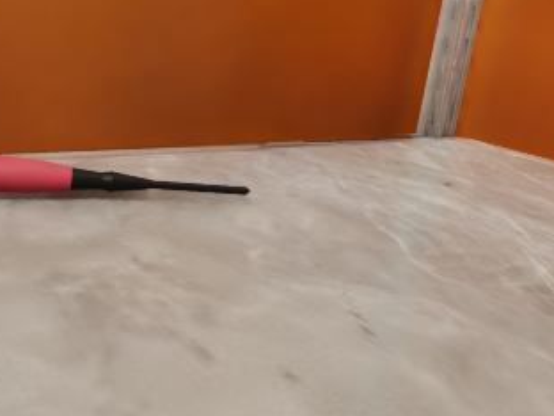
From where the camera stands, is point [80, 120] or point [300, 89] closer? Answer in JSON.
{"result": "point [80, 120]"}
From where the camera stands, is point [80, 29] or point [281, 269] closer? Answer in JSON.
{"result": "point [281, 269]"}
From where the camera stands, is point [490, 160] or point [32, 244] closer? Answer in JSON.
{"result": "point [32, 244]"}
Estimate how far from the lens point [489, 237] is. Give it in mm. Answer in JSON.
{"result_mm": 347}
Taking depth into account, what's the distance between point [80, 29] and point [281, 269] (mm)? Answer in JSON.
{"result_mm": 255}
